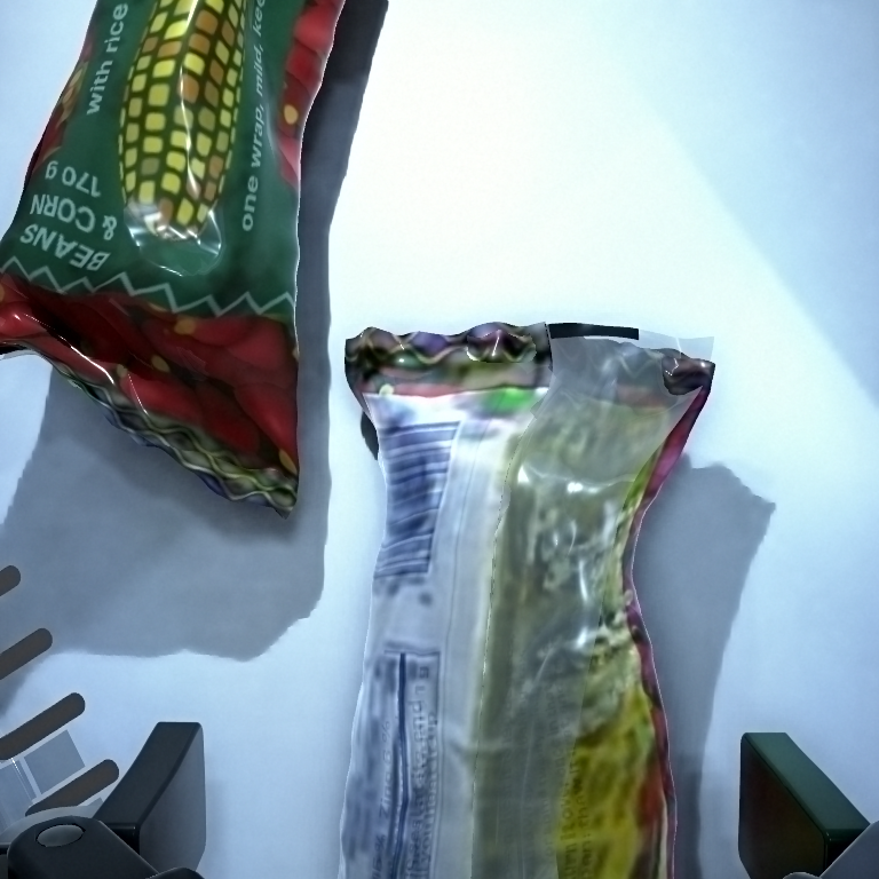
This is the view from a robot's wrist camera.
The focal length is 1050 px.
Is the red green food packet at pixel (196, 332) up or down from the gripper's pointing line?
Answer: Up.
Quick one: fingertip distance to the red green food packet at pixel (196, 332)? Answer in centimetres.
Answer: 8.9 centimetres.
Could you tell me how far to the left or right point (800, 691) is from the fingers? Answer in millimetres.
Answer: 62 millimetres to the right.
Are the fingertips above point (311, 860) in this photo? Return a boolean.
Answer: True.
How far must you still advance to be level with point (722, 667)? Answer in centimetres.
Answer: 1.9 centimetres.
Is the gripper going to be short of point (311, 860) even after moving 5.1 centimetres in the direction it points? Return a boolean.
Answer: False
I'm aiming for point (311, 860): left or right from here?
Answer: Left.
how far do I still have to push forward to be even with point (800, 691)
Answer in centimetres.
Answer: 1.6 centimetres.
